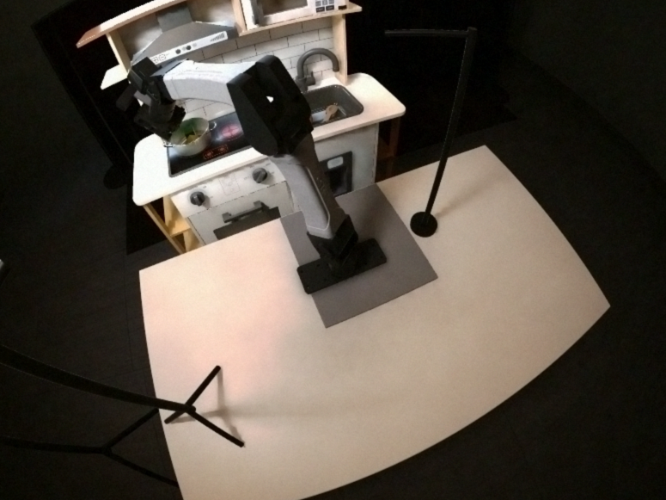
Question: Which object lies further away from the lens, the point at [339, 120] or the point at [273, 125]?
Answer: The point at [339, 120].

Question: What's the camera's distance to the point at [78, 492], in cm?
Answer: 70.6 centimetres.

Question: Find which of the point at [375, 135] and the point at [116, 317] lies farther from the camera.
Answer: The point at [116, 317].

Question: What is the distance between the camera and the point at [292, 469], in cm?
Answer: 51.3 centimetres.

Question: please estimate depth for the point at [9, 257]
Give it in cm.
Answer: 127.1 centimetres.

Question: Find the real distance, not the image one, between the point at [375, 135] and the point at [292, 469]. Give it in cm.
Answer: 86.1 centimetres.

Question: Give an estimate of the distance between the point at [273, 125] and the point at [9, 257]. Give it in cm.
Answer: 214.9 centimetres.

